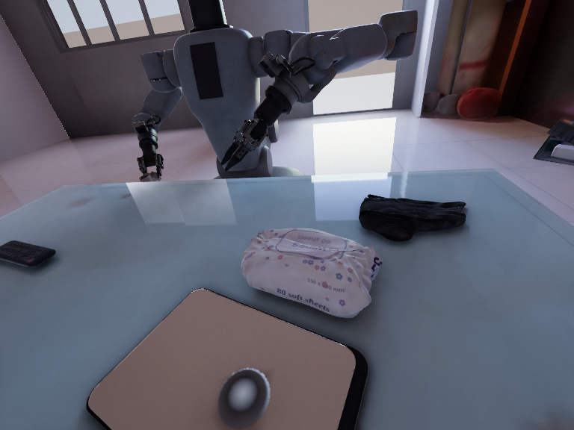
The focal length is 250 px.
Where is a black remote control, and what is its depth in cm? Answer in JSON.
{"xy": [11, 248], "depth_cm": 51.2}
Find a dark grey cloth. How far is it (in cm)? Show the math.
Location: (405, 224)
Edges: (358, 216), (463, 224)
Size in pixels = √((463 - 358)² + (224 - 216)²) = 105 px
Real size ≈ 17.8 cm
Distance = focal length × real size / size in pixels = 250 × 17.8 / 105 = 42.4 cm
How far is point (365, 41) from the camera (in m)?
0.57
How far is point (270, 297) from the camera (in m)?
0.36
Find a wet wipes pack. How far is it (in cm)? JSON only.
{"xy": [334, 289], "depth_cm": 28.5}
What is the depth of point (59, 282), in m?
0.43
